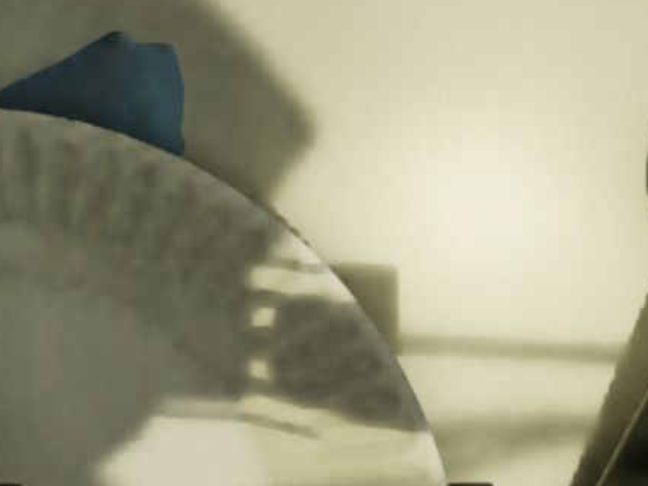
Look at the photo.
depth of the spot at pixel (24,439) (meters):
0.195
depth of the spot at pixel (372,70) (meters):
0.182
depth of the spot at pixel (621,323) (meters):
0.201
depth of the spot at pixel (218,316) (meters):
0.185
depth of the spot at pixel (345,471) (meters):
0.194
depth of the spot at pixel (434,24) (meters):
0.180
